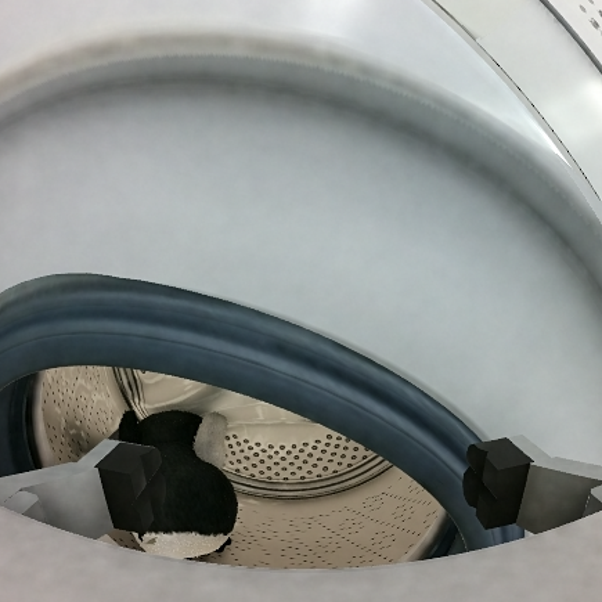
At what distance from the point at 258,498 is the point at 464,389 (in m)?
0.552

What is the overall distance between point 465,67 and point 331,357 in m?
0.092

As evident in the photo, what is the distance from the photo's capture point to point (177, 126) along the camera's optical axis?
0.100 metres

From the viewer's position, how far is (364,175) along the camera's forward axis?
10.0 cm

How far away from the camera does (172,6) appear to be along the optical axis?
7.5 centimetres

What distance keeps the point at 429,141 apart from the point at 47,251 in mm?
130

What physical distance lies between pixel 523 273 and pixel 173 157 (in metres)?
0.113

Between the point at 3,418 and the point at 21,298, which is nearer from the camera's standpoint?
the point at 21,298

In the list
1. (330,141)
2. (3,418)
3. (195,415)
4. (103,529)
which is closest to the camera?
(103,529)

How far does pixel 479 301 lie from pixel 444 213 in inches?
1.14

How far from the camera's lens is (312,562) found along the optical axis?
423mm

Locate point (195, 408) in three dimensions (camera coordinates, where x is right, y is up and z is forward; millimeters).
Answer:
(-150, -157, 515)

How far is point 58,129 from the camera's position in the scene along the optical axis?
10.2cm

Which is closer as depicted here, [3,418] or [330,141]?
[330,141]

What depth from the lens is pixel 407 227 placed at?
0.103m

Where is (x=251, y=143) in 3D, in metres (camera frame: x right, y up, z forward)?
(-0.015, 0.044, 0.100)

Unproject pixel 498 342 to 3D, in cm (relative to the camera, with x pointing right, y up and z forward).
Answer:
(6.3, -1.5, 10.9)

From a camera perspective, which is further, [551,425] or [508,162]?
[551,425]

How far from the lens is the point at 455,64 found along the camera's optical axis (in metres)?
0.078

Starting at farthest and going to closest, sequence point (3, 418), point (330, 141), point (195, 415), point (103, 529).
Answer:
point (195, 415)
point (3, 418)
point (330, 141)
point (103, 529)

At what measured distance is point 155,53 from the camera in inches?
3.28

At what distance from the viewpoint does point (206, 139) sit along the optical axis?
100 mm
